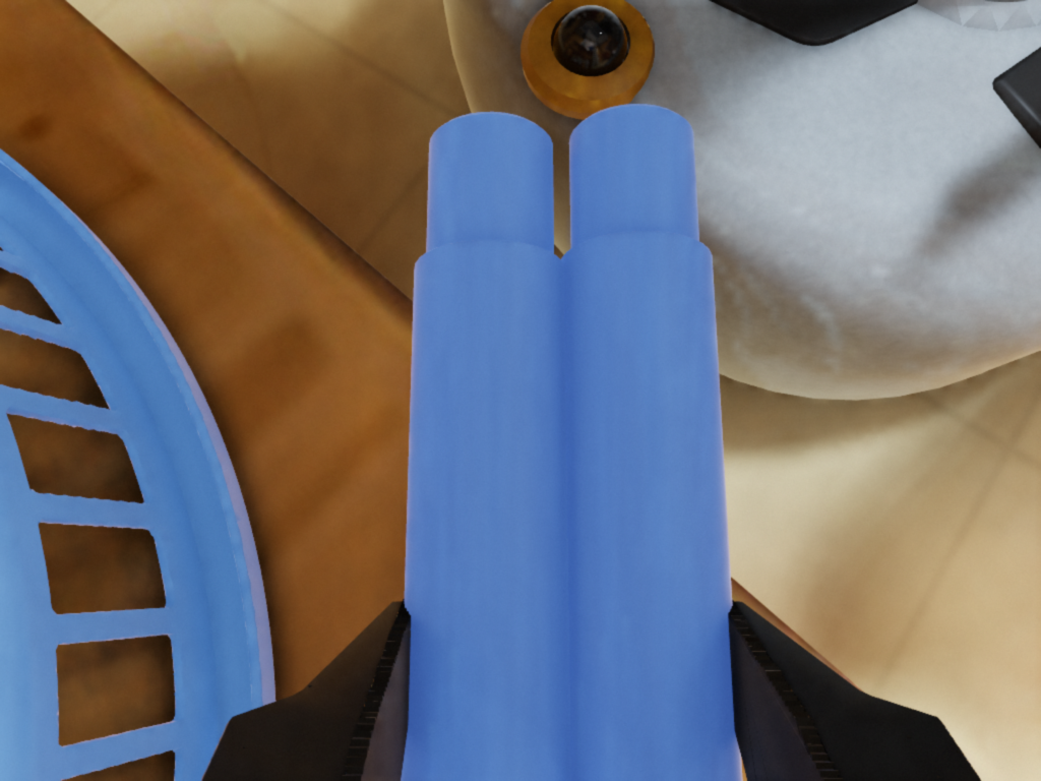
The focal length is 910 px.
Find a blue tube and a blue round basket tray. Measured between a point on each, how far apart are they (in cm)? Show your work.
Blue tube: pixel (472, 348), depth ≈ 11.4 cm
Blue round basket tray: pixel (228, 588), depth ≈ 18.7 cm
Difference across the image ≈ 7.1 cm
Depth difference = 18.7 − 11.4 = 7.3 cm
Total distance = √(difference across the image² + depth difference²) = √(7.1² + 7.3²) = 10.2 cm
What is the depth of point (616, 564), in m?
0.109
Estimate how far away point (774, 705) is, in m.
0.091
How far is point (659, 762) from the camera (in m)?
0.102
